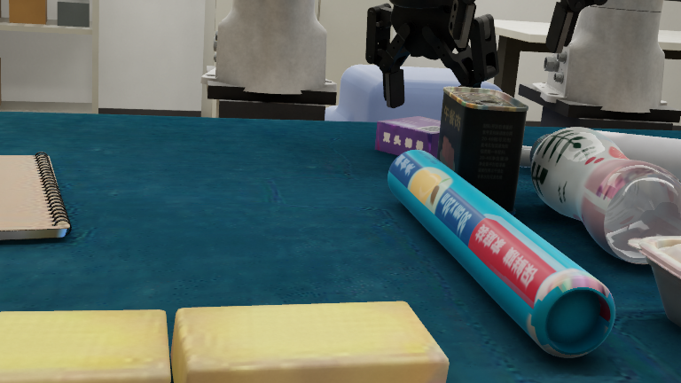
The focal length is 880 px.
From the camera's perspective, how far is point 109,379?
1.108ft

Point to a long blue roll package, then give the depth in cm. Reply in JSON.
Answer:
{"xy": [554, 315], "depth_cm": 44.8}

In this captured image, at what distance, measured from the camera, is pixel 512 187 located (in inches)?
27.52

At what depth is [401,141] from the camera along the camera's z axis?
887 millimetres

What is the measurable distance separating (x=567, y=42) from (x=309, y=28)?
51.6 centimetres

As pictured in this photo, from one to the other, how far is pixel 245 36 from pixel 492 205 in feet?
2.212

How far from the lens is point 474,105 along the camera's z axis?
0.678 m

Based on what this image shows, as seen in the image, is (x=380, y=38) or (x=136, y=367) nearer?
(x=136, y=367)

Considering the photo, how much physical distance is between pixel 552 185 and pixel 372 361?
35.9 centimetres

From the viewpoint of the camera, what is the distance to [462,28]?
0.705 meters

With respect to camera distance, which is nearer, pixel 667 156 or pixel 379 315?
pixel 379 315

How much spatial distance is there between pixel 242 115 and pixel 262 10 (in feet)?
0.456

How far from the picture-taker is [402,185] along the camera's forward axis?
0.670 m

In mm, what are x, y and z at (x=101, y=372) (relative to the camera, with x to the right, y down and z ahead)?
(-92, 70, 341)

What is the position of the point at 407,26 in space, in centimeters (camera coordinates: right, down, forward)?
(6.5, -16.0, 85.8)

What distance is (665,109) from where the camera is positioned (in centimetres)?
126.5

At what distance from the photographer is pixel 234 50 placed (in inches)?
46.11

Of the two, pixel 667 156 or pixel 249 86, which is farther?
pixel 249 86
